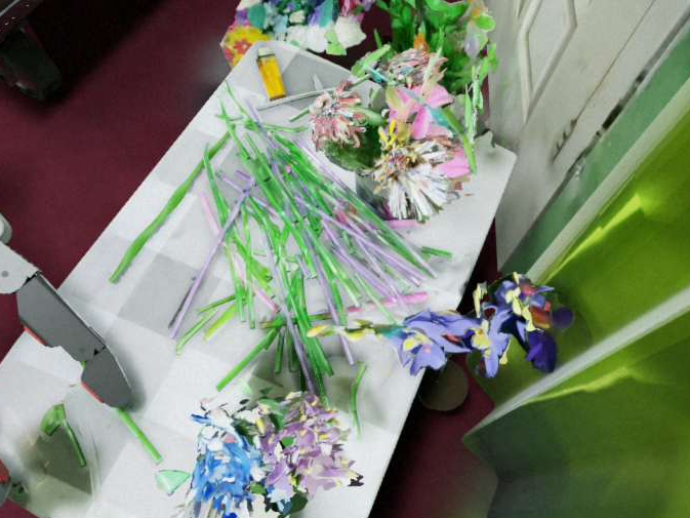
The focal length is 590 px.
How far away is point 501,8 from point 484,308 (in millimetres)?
682

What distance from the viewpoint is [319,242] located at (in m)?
0.66

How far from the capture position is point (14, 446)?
0.58 meters

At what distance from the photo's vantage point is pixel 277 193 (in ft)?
2.28

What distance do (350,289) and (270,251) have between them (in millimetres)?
96

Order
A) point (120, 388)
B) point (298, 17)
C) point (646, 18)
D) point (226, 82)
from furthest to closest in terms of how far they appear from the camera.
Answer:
1. point (298, 17)
2. point (226, 82)
3. point (120, 388)
4. point (646, 18)

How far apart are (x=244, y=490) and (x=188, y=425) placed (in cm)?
23.0

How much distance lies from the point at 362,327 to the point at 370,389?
0.07 metres

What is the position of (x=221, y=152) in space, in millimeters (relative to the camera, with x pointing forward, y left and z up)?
(721, 150, 130)

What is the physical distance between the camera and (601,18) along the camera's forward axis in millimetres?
608

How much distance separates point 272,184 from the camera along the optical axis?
70.0 cm

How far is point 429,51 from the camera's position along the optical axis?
882 millimetres

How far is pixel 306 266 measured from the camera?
2.184ft

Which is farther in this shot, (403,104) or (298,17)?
(298,17)

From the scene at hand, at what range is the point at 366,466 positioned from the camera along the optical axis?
0.58 metres

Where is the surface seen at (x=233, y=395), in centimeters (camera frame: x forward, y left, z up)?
(60.7, 11.4, -13.8)

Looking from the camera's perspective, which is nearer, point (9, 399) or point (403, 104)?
point (403, 104)

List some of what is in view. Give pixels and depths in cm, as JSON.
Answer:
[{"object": "purple-blue flower stem", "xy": [434, 346], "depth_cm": 58.0}, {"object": "green rod", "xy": [301, 157], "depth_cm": 70.9}, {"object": "lime strip", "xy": [225, 320], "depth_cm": 63.2}, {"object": "potted flowers", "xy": [398, 168], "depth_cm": 52.9}]
